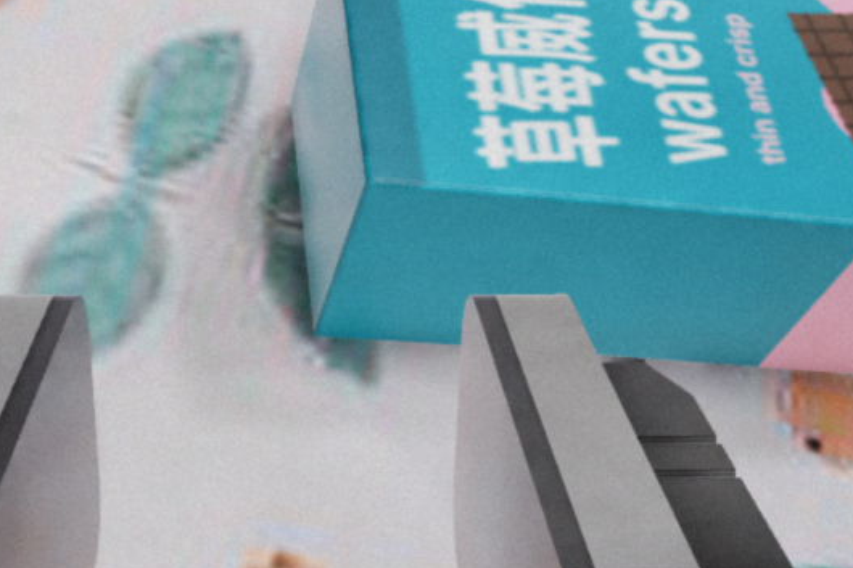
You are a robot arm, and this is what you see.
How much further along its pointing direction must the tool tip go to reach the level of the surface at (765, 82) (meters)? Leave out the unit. 0.137
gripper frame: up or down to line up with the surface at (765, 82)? down
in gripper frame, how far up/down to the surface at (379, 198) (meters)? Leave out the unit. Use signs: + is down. 0.020
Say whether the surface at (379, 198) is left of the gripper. No
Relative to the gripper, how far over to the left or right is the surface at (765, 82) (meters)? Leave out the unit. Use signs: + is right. 0.076
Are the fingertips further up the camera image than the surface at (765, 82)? No
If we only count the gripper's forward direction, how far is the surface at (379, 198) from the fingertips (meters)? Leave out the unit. 0.110
